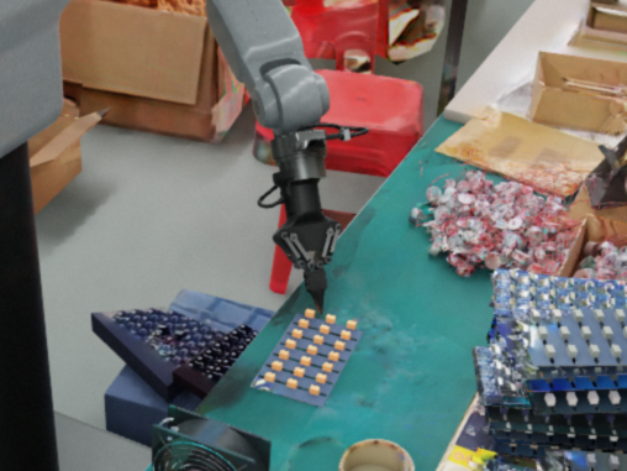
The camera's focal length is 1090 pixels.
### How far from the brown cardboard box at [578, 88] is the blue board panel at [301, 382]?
3.3 feet

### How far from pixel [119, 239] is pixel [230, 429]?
6.2 feet

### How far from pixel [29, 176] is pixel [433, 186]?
2.3 feet

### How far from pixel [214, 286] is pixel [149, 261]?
0.7 feet

